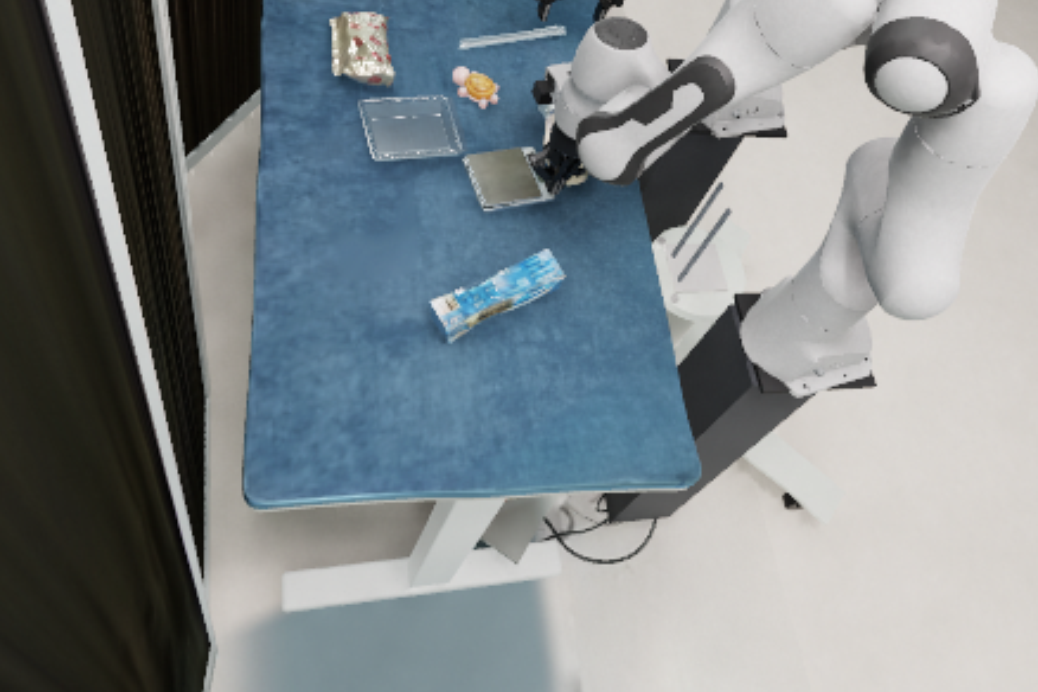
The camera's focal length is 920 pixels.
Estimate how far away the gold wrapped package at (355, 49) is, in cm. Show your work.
Physical span ≈ 9.1 cm
Edges: (332, 51), (388, 48)
Apparent span = √((388 − 332)² + (51 − 48)²) = 56 px
Distance = focal length × physical span / apparent span = 920 × 9.1 / 56 = 149.5 cm
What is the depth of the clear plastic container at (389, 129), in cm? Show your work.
Physical span ≈ 15.2 cm
Edges: (365, 130), (462, 123)
Apparent span = √((462 − 365)² + (130 − 123)²) = 97 px
Distance = focal length × physical span / apparent span = 920 × 15.2 / 97 = 144.2 cm
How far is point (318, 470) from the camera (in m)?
1.136
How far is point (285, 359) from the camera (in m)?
1.199
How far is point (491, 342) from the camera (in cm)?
130.0
